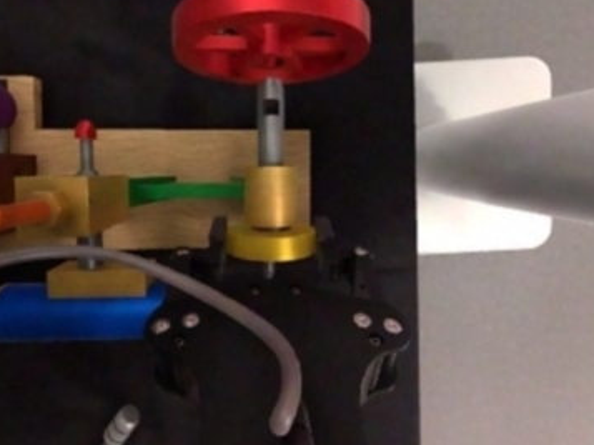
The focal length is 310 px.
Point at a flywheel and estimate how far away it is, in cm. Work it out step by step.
Position in the image: (282, 32)
Endpoints: (171, 29), (368, 29)
Span in the image = 368 - 171 = 197 px
True span ≈ 8.7 cm
Distance from the camera = focal length × true span / span in the image = 310 × 8.7 / 197 = 13.7 cm
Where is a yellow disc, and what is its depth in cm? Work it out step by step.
Position in the image: (301, 244)
Endpoints: (226, 250), (315, 250)
Span in the image = 315 - 226 = 89 px
True span ≈ 4.5 cm
Distance from the camera = focal length × true span / span in the image = 310 × 4.5 / 89 = 15.7 cm
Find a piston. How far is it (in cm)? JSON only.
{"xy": [128, 420], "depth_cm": 25.0}
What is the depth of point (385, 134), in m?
0.27
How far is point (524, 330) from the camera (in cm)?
107.9
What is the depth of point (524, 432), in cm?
109.2
